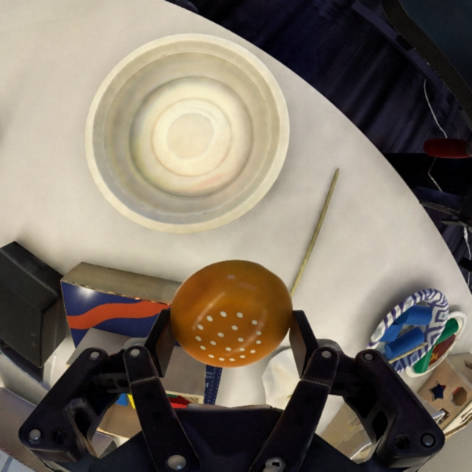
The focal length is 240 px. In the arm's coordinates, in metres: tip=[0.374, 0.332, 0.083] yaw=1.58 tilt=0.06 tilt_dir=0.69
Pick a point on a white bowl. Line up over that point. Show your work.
White bowl: pixel (188, 158)
Spot straight below the gripper: (229, 254)
Error right in the image ≈ -0.037 m
Error up in the image ≈ 0.096 m
Image right, in the arm's axes = (cos(yaw), sin(yaw)) = (cos(1.58), sin(1.58)) = (-0.009, 1.000)
Image up, in the arm's axes = (-sin(yaw), cos(yaw)) = (-1.000, -0.009)
Move = error right · image right + error up · image up = -0.037 · (-0.009, 1.000) + 0.096 · (-1.000, -0.009) = (-0.096, -0.038) m
New position = tip + move = (0.374, 0.332) + (-0.096, -0.038) = (0.278, 0.294) m
Length of the move = √((-0.096)² + (-0.038)²) = 0.103 m
Lined up to begin with (within 0.02 m)? 0.103 ≥ 0.02, so no
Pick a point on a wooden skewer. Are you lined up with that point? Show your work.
Wooden skewer: pixel (335, 177)
Spot straight below the gripper: (229, 254)
Error right in the image ≈ 0.106 m
Error up in the image ≈ 0.081 m
Image right, in the arm's axes = (cos(yaw), sin(yaw)) = (cos(1.58), sin(1.58)) = (-0.009, 1.000)
Image up, in the arm's axes = (-sin(yaw), cos(yaw)) = (-1.000, -0.009)
Move = error right · image right + error up · image up = 0.106 · (-0.009, 1.000) + 0.081 · (-1.000, -0.009) = (-0.082, 0.105) m
New position = tip + move = (0.374, 0.332) + (-0.082, 0.105) = (0.292, 0.437) m
Length of the move = √((-0.082)² + 0.105²) = 0.133 m
Lined up (within 0.02 m)? 0.133 ≥ 0.02, so no
